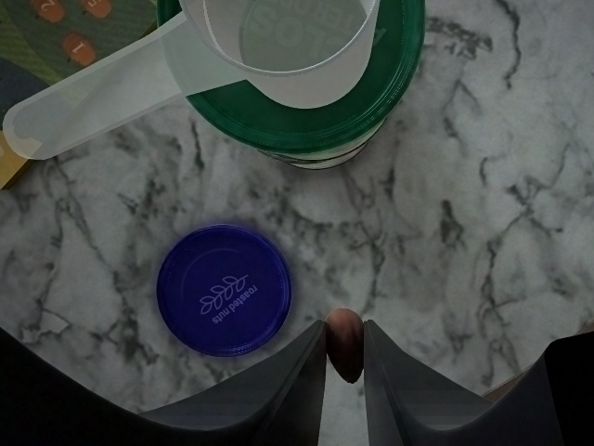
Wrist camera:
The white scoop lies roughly 100 millimeters from the fingertips.
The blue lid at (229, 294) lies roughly 164 millimeters from the fingertips.
